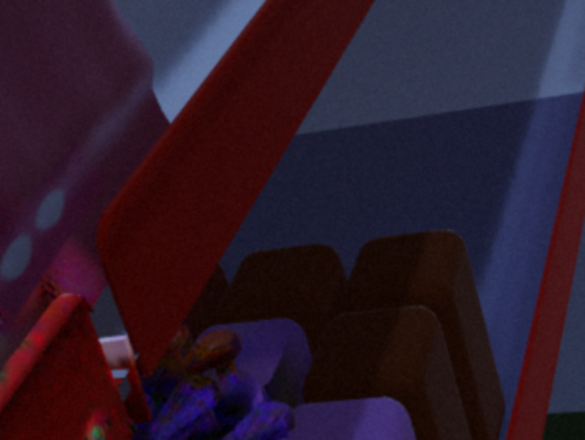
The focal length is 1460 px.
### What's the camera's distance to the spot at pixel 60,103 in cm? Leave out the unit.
40.1

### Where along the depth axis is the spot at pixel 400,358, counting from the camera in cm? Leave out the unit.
72.7

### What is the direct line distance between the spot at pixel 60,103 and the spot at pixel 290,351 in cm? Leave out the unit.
39.3

